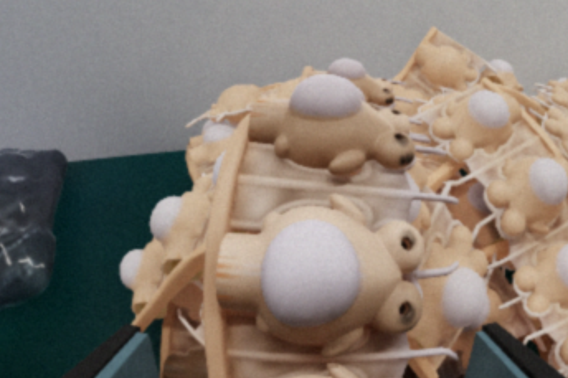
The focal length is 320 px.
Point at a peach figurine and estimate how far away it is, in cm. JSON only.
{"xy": [312, 131], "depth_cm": 7.6}
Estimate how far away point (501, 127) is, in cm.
12.0
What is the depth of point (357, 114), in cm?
7.9
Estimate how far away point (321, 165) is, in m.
0.078
